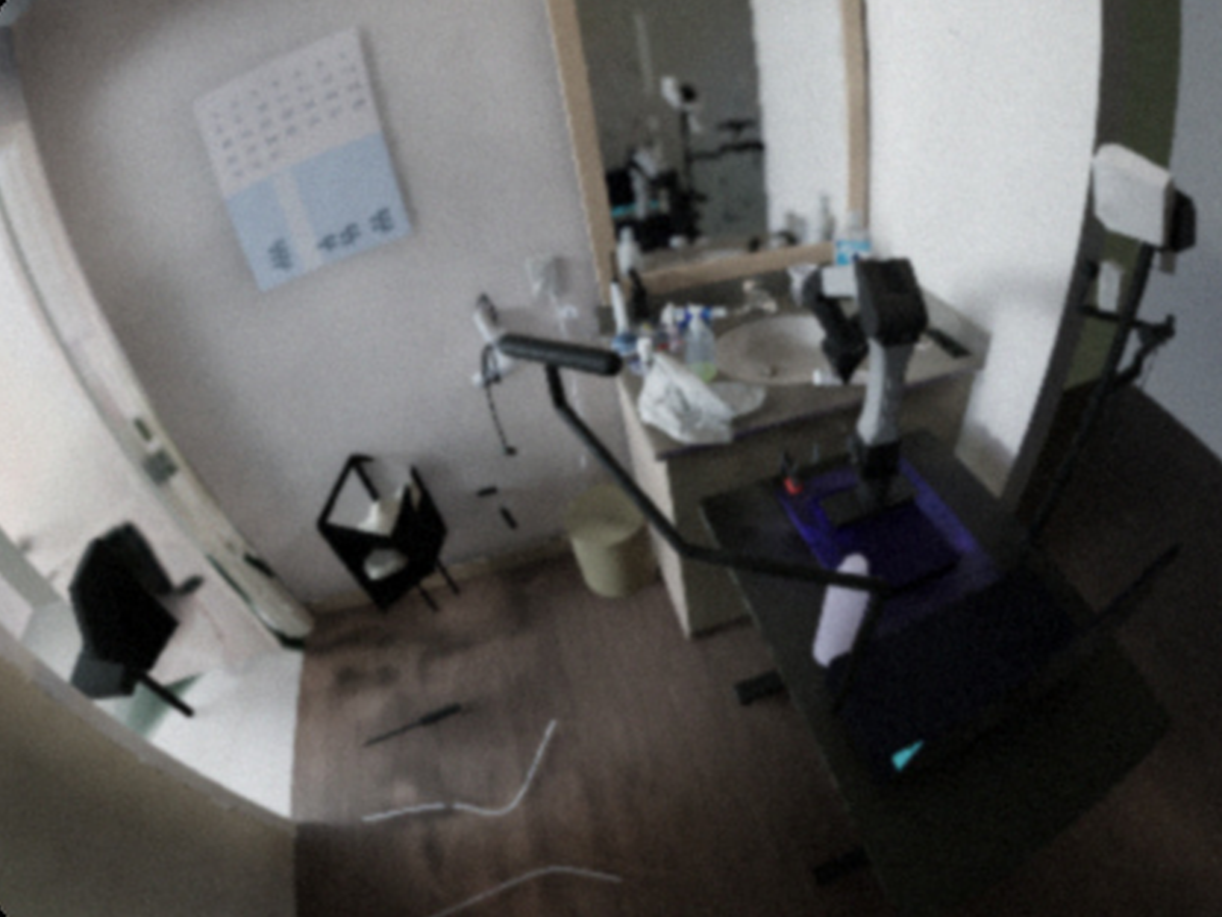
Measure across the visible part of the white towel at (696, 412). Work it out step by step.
Real size ≈ 12.8 cm
Edge pixels: (686, 443), (707, 382)
Apparent size = √((707 − 686)² + (443 − 382)²) = 65 px
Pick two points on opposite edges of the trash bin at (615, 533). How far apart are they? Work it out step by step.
Real size ≈ 38.2 cm
Edge pixels: (593, 488), (632, 593)
Apparent size = √((632 − 593)² + (593 − 488)²) = 112 px
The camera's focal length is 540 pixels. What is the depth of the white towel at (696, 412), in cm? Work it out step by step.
Depth = focal length × real size / apparent size = 540 × 12.8 / 65 = 106.3 cm
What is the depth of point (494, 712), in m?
1.548
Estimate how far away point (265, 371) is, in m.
1.280
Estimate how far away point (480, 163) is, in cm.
113.6
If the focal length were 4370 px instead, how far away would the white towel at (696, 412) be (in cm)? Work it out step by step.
Depth = focal length × real size / apparent size = 4370 × 12.8 / 65 = 860.6 cm
